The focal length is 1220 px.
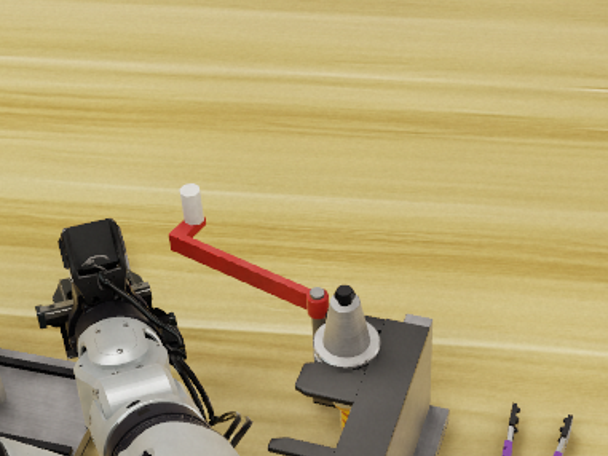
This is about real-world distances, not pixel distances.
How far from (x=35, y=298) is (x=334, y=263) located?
9.61 inches

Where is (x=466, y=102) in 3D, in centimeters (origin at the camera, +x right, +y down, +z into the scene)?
(15.3, -11.7, 115.0)

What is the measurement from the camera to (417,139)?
111.2 centimetres

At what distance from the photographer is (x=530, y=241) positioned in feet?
3.290

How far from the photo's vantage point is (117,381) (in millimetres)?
681

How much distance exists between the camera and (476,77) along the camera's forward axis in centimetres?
118.0

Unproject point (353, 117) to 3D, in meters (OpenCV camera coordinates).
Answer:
(0.046, -0.103, 1.143)

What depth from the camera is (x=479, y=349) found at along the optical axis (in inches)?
36.06

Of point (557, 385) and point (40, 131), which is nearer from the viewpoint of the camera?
point (557, 385)

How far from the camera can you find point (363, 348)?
2.547 ft

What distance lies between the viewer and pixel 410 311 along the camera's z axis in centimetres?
94.9

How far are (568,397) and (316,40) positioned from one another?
0.513 m

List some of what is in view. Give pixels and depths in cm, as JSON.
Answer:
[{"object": "dark grey rack", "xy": [386, 394], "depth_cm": 75.7}]

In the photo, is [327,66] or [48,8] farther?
[48,8]

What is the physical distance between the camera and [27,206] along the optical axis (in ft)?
3.508

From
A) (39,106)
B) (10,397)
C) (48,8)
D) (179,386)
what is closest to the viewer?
(179,386)

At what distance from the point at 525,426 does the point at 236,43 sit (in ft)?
1.820

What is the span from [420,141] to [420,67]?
117mm
